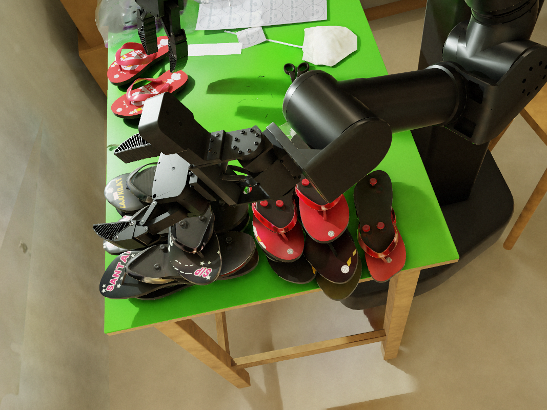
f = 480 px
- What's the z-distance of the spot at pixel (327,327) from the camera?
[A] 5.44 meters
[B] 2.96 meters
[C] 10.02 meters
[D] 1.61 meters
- [D] 1.61 meters
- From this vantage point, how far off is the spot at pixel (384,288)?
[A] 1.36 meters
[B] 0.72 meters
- [A] 1.36 meters
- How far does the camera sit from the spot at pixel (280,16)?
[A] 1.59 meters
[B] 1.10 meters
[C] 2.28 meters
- [B] 1.10 meters
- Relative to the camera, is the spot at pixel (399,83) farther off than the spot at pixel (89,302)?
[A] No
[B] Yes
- [A] No
